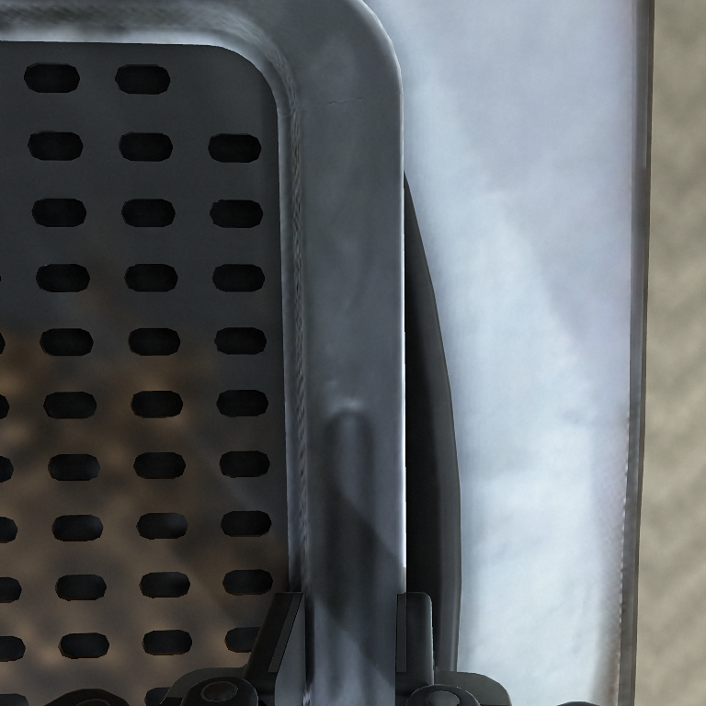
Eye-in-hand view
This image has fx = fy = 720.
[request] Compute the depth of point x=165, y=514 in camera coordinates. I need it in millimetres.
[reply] About 174 mm.
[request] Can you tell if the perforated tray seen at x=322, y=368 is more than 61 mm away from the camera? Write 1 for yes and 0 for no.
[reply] 1
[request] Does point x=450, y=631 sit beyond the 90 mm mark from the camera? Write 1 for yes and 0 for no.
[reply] 1
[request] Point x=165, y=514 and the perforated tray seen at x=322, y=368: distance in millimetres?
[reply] About 60 mm.
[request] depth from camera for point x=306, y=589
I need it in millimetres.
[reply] About 153 mm.
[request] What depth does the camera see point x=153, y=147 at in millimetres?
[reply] About 162 mm.
